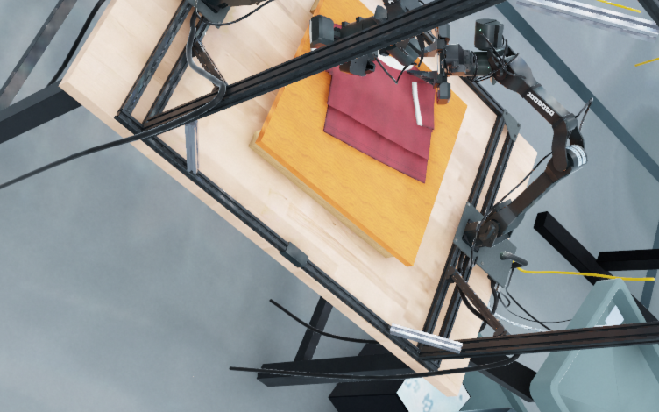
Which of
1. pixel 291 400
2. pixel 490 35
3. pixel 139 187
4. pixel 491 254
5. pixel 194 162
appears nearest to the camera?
pixel 194 162

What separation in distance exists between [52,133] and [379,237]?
97.9 cm

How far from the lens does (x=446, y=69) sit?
2.50m

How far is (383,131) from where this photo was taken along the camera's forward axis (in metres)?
2.43

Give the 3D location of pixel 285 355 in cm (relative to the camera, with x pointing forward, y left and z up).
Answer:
(321.3, 13.3, -44.9)

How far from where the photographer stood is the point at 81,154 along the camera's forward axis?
218.6 cm

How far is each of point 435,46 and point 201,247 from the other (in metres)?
0.98

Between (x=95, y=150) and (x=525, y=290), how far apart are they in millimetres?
2283

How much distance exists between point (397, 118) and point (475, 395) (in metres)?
1.32

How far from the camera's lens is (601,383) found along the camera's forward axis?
2.93 meters

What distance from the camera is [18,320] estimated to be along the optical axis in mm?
2669

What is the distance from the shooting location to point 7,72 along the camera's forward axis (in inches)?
108.56

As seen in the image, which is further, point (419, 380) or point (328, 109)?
point (419, 380)

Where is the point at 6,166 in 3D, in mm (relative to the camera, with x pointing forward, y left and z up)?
(2714, 820, 101)

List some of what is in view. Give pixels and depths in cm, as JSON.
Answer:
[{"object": "board", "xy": [397, 220], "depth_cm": 243.7}]

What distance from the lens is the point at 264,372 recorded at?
9.688 ft

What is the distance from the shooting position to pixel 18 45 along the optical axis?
2.79 metres

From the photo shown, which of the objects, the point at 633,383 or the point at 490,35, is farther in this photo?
the point at 633,383
